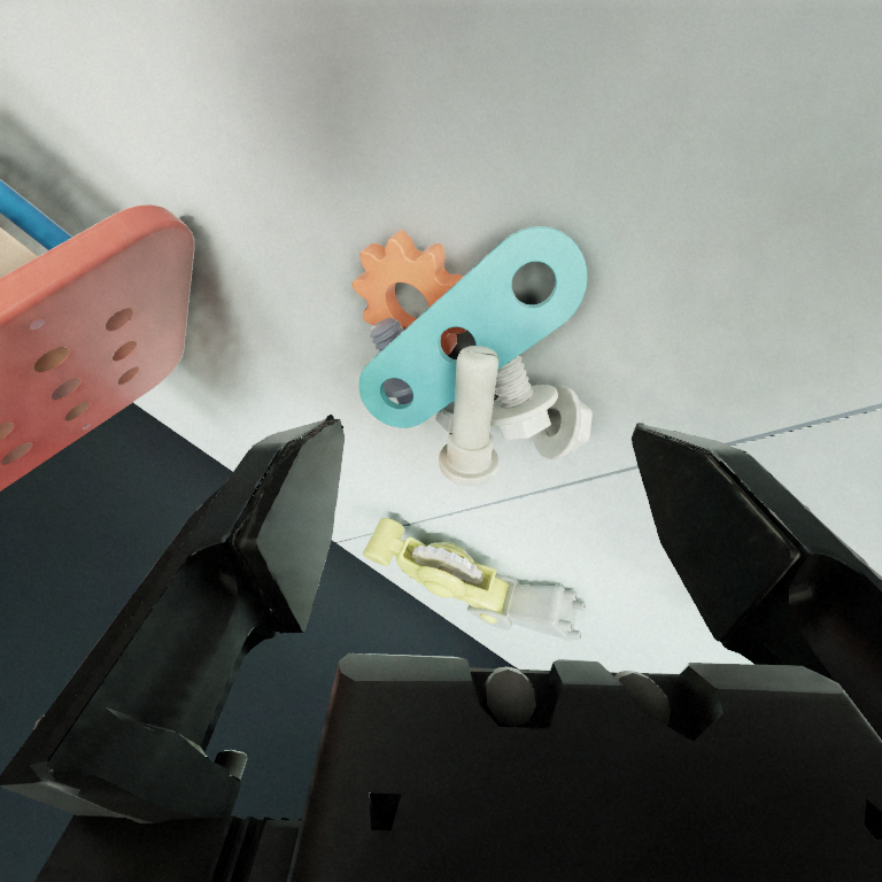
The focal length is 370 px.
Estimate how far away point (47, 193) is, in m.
0.221
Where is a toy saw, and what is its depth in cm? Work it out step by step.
Pixel: (551, 605)
Opposite edges: (367, 543), (574, 624)
Size in pixels = √((574 − 367)² + (624 − 543)²) = 222 px
Real size ≈ 18.3 cm
Depth = focal length × real size / size in pixels = 370 × 18.3 / 222 = 30.5 cm
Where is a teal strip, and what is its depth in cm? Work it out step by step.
Pixel: (469, 300)
Opposite edges: (378, 420), (576, 244)
Size in pixels = √((576 − 378)² + (420 − 244)²) = 265 px
Real size ≈ 10.3 cm
Depth = focal length × real size / size in pixels = 370 × 10.3 / 265 = 14.4 cm
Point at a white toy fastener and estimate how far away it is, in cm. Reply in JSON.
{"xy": [467, 466], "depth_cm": 16.1}
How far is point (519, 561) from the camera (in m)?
0.321
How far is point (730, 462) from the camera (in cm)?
7.1
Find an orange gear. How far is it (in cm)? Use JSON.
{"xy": [396, 262], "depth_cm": 14.6}
